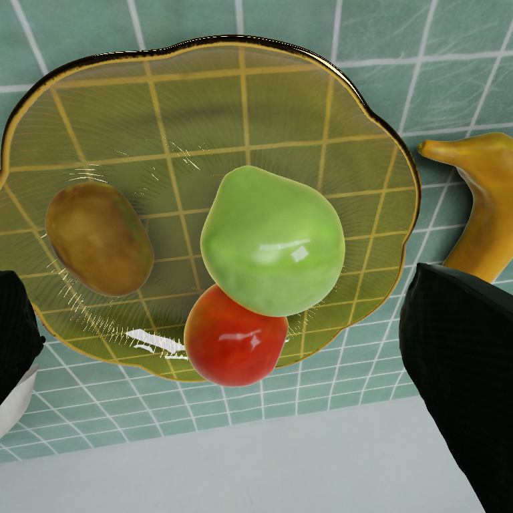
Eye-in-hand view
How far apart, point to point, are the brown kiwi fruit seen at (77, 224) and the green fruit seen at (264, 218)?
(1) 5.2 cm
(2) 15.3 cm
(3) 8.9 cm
(3) 8.9 cm
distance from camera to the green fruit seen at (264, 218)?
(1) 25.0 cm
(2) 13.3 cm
(2) 13.3 cm
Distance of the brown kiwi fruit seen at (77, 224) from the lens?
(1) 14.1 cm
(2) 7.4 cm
(1) 14.1 cm
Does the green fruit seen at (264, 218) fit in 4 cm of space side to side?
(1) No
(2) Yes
(1) No
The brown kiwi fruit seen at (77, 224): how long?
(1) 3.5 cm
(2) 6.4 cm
(2) 6.4 cm
